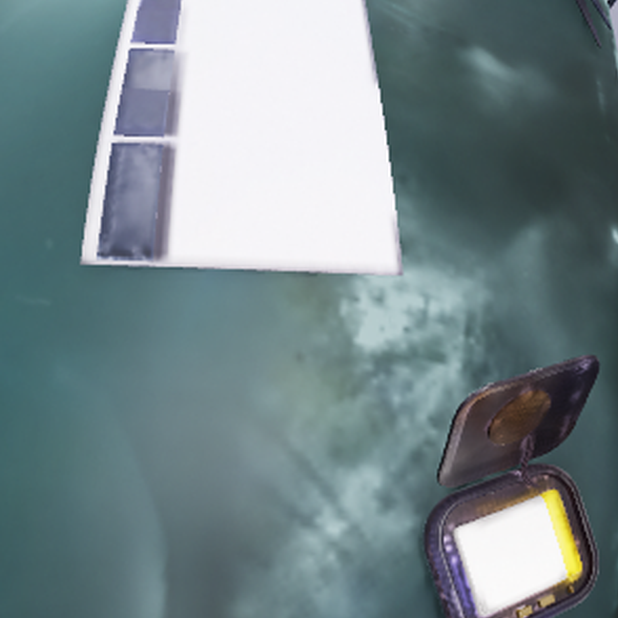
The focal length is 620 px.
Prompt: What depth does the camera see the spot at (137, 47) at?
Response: approximately 20.0 cm

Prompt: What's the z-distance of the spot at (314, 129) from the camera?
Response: approximately 19.8 cm

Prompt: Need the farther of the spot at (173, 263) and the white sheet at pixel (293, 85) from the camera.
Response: the white sheet at pixel (293, 85)

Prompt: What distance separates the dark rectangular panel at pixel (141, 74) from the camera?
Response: approximately 19.5 cm

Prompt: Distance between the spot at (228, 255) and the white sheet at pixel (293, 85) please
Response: approximately 7.1 cm

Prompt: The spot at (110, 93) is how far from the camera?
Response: approximately 18.9 cm

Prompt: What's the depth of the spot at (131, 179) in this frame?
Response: approximately 17.8 cm

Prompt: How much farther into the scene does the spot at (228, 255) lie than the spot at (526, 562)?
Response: approximately 2.7 cm

